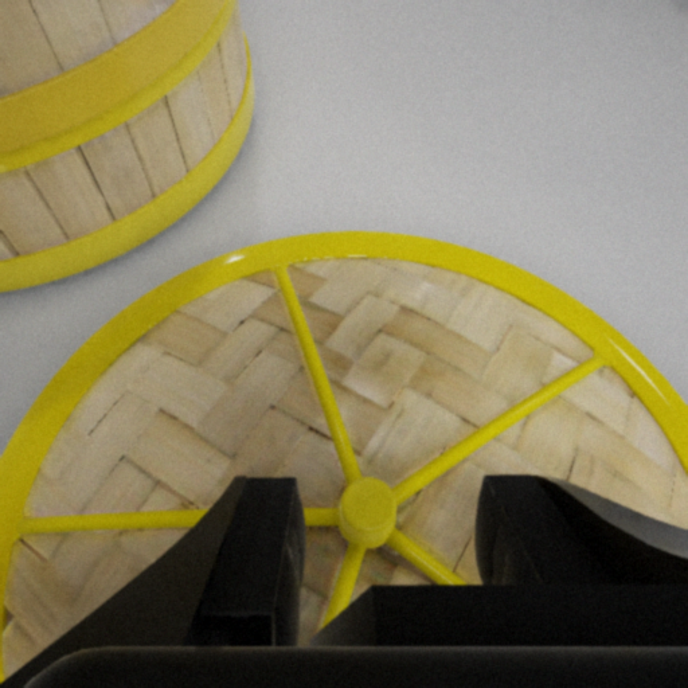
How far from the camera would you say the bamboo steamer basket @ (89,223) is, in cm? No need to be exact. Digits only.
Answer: 21
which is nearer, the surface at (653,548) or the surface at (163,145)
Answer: surface at (653,548)
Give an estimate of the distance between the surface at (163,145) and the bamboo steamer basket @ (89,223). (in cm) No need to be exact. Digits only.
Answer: 4
